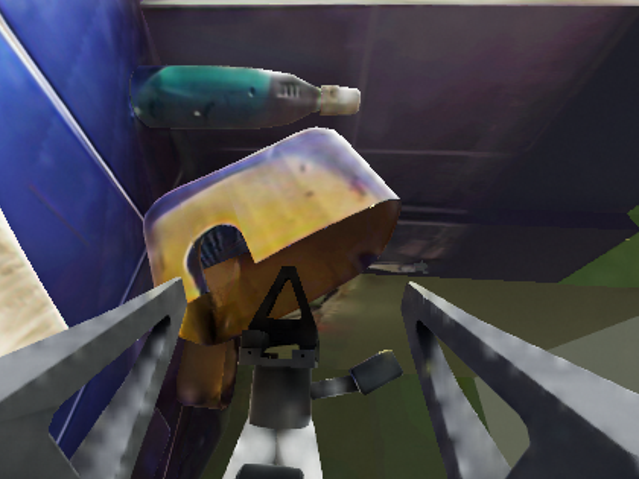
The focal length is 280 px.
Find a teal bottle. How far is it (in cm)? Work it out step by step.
Pixel: (151, 99)
Opposite edges: (131, 97), (320, 97)
Size in pixels = 320 − 131 = 189 px
True size ≈ 22.6 cm
Distance from the camera = focal length × true size / size in pixels = 280 × 22.6 / 189 = 33.5 cm
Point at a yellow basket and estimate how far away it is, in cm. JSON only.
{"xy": [323, 221], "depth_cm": 18.1}
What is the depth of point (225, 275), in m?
0.329
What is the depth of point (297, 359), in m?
0.233
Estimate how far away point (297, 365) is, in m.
0.231
